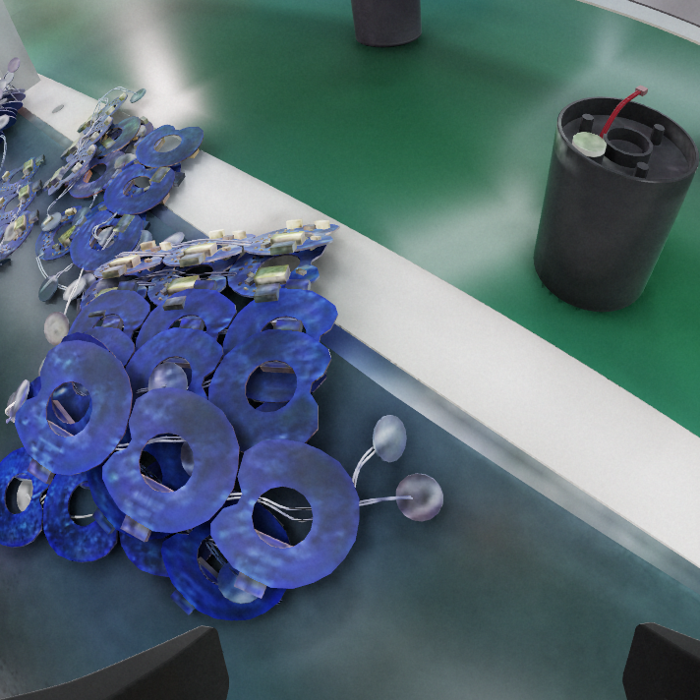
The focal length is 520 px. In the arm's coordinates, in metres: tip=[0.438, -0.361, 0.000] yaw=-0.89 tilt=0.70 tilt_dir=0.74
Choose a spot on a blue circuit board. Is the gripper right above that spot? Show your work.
Blue circuit board: at (79, 242)
Going straight down, the gripper lands at: (433, 652)
Offset right in the picture ≈ -0.204 m
Offset up in the picture ≈ 0.198 m
Picture right, in the arm's axes = (cos(yaw), sin(yaw)) = (cos(-0.89), sin(-0.89)) = (0.629, -0.777)
Picture up, in the arm's axes = (-sin(yaw), cos(yaw)) = (0.777, 0.629)
Move = offset right × picture right + offset up × picture up = -0.204 × (0.629, -0.777) + 0.198 × (0.777, 0.629) = (0.026, 0.283) m
Goal = tip + move = (0.438, -0.361) + (0.026, 0.283) = (0.464, -0.078) m
Distance to move = √(0.026² + 0.283²) = 0.284 m
Lined up (within 0.02 m)? 0.284 ≥ 0.02, so no
